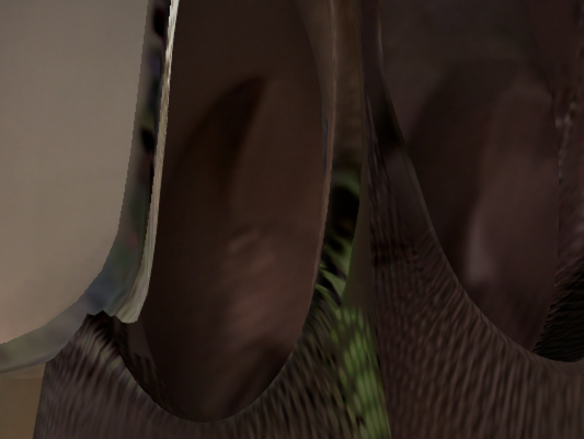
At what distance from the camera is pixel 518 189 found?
200 mm

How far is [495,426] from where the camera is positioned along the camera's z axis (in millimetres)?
129

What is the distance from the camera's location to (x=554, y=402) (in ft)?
0.422

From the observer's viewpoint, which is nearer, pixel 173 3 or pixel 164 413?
pixel 164 413

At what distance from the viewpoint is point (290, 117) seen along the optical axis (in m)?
0.196

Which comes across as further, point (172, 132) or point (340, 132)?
point (172, 132)

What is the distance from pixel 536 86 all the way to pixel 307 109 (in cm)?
7.3

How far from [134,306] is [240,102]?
71 millimetres

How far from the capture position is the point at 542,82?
0.211 meters

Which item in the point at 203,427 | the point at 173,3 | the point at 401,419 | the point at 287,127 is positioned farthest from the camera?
the point at 287,127

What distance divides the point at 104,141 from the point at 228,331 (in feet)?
0.224

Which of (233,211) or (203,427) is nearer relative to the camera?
(203,427)

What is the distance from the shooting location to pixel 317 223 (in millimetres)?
188

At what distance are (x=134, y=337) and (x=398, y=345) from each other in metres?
0.063

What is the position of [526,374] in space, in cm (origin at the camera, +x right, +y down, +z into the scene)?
(4.4, 2.9, 12.9)

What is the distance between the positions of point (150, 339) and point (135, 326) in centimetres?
1.2

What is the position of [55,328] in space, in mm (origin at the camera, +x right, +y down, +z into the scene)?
(-43, 20, 122)

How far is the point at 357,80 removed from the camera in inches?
6.01

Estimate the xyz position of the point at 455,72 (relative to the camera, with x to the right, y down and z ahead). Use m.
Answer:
(0.050, -0.045, 0.211)

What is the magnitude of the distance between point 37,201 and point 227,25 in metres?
0.097

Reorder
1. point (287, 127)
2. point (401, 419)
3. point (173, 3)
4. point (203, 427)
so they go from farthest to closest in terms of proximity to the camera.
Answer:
1. point (287, 127)
2. point (173, 3)
3. point (401, 419)
4. point (203, 427)

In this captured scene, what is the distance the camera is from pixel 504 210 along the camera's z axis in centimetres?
19.8

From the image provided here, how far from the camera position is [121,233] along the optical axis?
12.7cm
